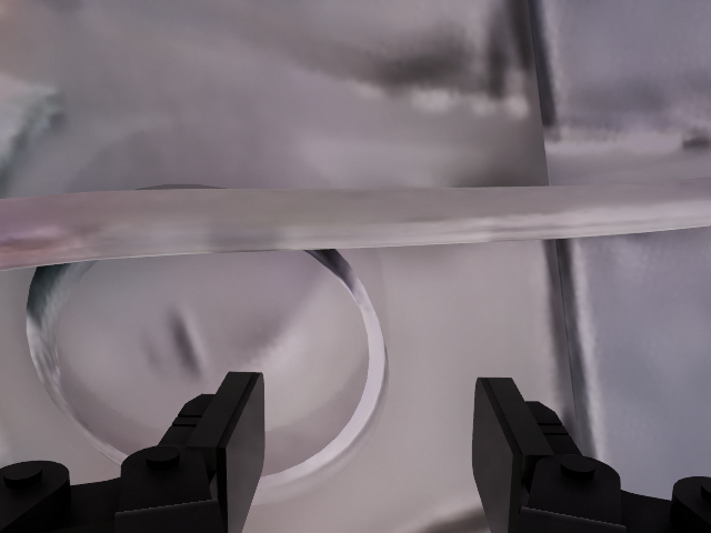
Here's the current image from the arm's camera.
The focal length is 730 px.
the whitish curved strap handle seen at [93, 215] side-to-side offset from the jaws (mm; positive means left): 56
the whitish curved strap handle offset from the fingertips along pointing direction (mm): 7
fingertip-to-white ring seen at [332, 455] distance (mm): 37
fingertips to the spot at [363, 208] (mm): 45
